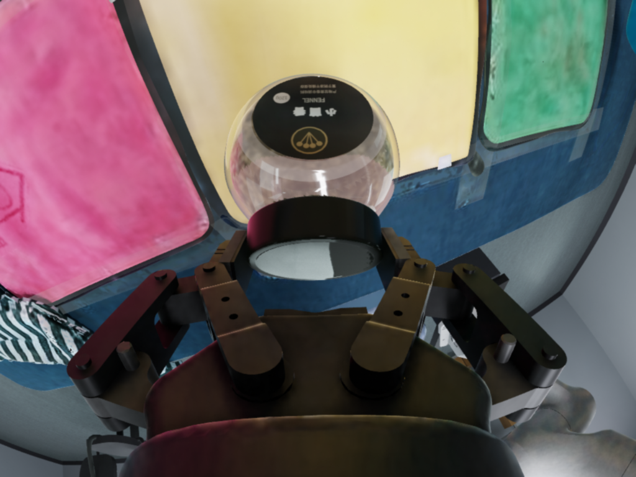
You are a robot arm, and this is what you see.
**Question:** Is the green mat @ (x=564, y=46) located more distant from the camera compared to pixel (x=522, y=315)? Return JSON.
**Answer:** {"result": true}

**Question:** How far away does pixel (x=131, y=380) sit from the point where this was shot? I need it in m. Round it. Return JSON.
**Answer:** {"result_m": 0.07}

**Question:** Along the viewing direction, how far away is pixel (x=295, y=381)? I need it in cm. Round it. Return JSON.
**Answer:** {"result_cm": 6}

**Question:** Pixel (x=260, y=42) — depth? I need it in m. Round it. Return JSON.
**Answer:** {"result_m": 0.19}

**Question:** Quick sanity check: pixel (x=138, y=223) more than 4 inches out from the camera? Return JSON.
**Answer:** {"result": true}

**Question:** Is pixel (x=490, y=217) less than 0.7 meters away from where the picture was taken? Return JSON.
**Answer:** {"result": true}

